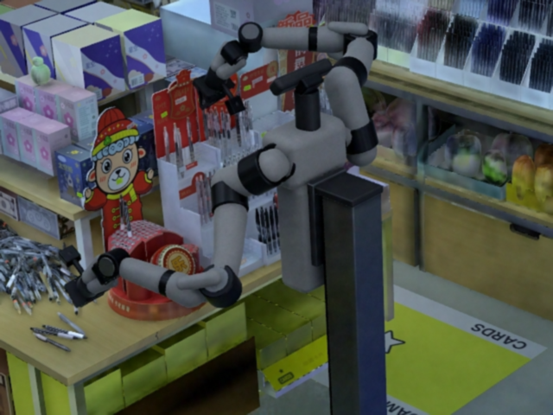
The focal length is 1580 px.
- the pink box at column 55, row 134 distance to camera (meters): 4.16
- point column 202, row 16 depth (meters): 4.65
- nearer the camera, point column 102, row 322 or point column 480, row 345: point column 102, row 322
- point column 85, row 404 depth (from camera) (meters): 3.96
